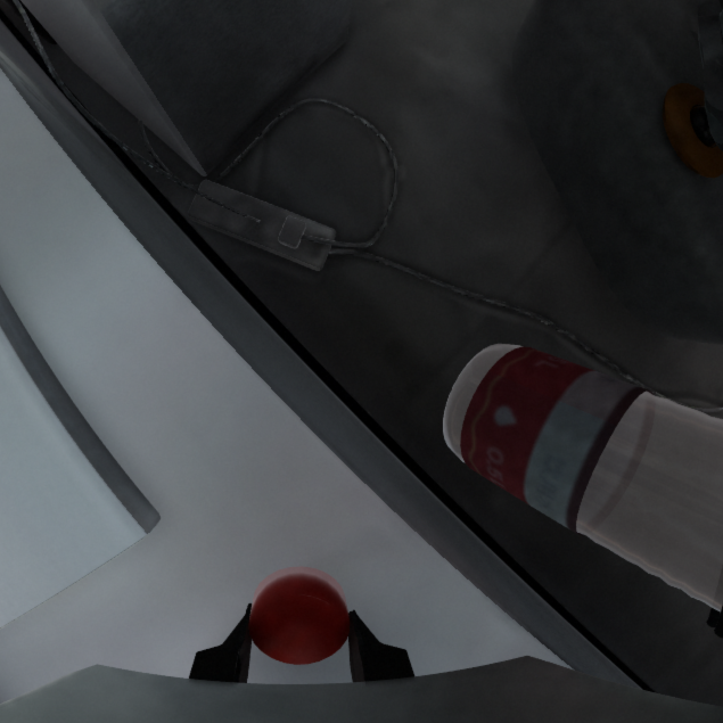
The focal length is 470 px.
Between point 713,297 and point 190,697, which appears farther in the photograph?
point 713,297

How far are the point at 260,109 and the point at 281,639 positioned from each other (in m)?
0.548

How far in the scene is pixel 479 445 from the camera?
19.5 cm

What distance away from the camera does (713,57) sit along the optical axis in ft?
0.608

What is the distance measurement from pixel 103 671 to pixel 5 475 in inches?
6.87

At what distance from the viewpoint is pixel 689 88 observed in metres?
0.332

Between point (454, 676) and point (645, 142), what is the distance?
47.5 centimetres

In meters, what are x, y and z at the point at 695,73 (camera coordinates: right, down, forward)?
(0.352, -0.263, 0.334)

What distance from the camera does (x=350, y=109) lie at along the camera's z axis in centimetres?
54.7

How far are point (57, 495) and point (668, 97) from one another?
1.746 ft

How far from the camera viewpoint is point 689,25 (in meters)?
0.329

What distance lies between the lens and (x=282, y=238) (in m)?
0.506

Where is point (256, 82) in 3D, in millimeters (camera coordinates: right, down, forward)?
(-109, -300, 440)

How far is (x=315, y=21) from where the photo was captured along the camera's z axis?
425 millimetres

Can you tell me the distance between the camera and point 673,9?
328 millimetres

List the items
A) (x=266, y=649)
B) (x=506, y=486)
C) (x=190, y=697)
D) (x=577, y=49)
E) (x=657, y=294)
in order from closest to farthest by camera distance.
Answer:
(x=190, y=697) → (x=266, y=649) → (x=506, y=486) → (x=577, y=49) → (x=657, y=294)

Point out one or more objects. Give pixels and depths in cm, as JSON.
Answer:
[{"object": "grey cord", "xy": [590, 350], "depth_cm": 60.3}, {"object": "small clear bottle", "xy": [674, 467], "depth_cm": 13.3}]

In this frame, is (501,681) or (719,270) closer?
(501,681)
